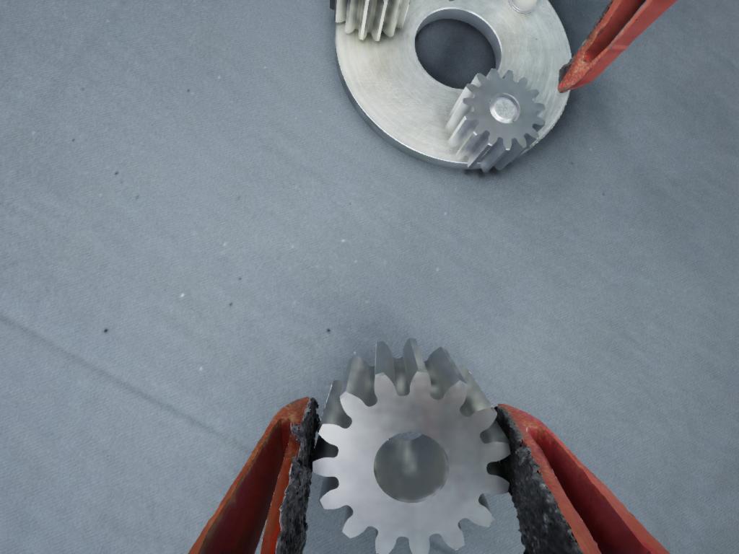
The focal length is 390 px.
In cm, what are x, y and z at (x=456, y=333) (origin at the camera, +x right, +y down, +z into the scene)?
(4.4, 2.9, 19.9)

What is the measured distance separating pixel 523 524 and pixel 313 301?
13.4 cm

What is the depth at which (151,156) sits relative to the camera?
193mm

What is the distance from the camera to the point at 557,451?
8.1cm

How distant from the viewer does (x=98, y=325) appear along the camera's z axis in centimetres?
17.7

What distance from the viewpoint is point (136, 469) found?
17.0cm

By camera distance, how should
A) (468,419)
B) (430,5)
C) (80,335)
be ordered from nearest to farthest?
1. (468,419)
2. (80,335)
3. (430,5)

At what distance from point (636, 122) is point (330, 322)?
0.22 metres

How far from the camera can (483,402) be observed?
83mm

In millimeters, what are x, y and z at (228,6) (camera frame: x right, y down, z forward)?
(-76, -146, 212)

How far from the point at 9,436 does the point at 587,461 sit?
26.4 cm

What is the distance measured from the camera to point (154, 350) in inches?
7.02

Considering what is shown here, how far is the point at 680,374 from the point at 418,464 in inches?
7.72

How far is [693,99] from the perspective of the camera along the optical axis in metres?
0.25

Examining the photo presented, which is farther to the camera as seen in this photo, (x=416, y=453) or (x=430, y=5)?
(x=430, y=5)

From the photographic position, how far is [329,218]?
20.0cm
